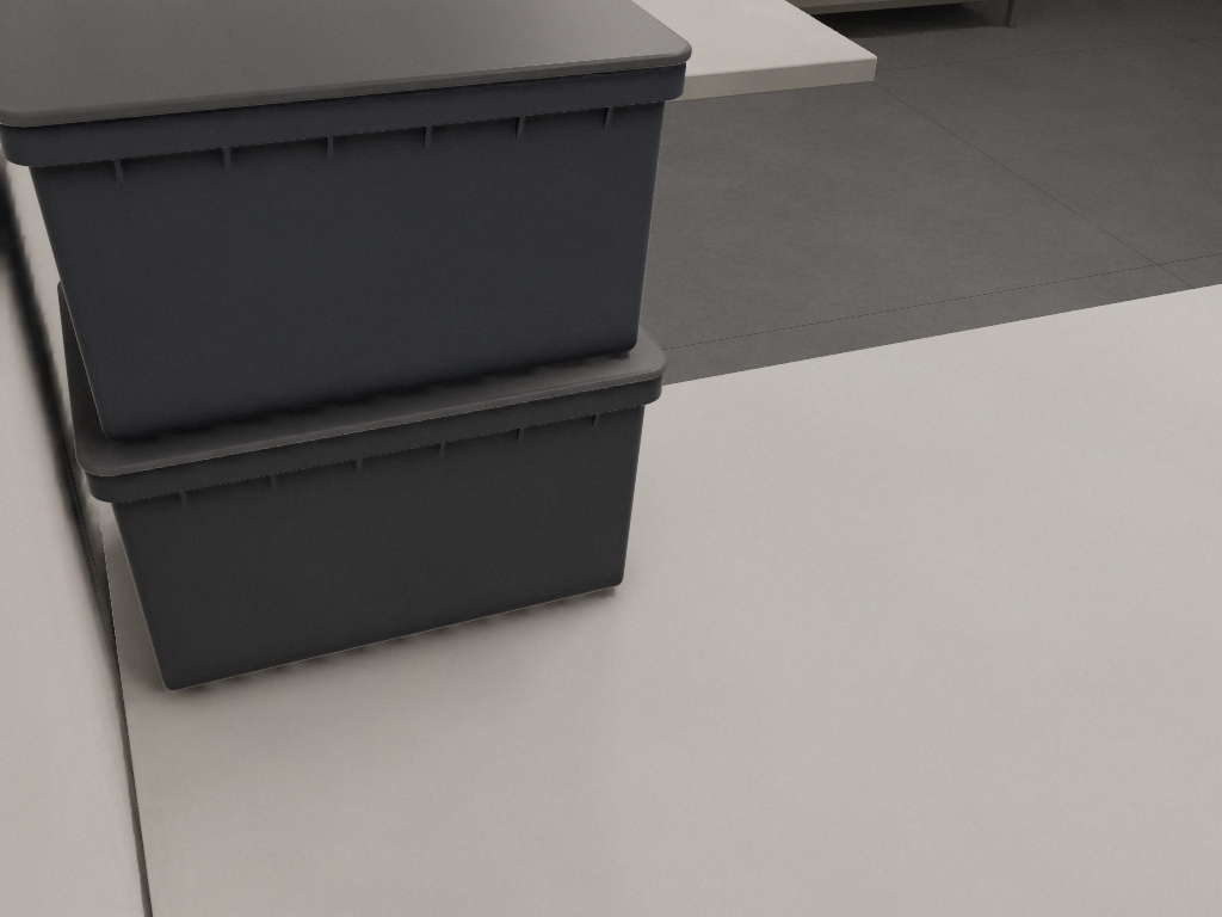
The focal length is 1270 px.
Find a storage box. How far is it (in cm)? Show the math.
Position in the image: (392, 557)
Edges: (133, 580), (633, 496)
Size in pixels = √((633 − 133)² + (580 − 496)²) = 507 px
Physical size ≈ 21.6 cm
Distance = focal length × physical size / size in pixels = 1270 × 21.6 / 507 = 54.1 cm
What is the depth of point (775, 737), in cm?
54.5
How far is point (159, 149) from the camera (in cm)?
40.2
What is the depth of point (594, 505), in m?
0.573
